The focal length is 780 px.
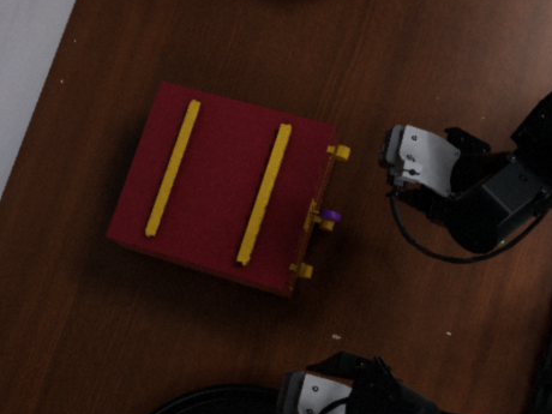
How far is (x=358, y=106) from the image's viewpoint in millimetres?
1036

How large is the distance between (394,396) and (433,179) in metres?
0.26

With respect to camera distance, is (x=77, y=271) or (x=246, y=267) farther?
(x=77, y=271)

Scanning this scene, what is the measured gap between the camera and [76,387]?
998 mm

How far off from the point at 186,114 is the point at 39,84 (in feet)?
0.87

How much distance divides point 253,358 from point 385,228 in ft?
0.77

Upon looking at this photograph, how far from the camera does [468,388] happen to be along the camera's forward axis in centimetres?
93.3

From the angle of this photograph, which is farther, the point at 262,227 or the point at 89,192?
the point at 89,192

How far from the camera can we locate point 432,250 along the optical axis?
978 millimetres

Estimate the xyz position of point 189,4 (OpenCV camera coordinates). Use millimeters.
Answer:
(-123, -286, 1106)

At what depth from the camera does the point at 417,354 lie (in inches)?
37.41

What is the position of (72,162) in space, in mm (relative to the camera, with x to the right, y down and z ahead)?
(-281, -61, 1073)

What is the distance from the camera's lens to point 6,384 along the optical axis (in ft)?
3.32

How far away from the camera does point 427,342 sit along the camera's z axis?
0.95 metres

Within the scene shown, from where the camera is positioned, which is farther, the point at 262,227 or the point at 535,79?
the point at 535,79

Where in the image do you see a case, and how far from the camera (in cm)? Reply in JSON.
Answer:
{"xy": [205, 207], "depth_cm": 94.2}

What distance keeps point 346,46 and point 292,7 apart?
9.6 cm

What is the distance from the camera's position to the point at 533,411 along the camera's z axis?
2.900 feet
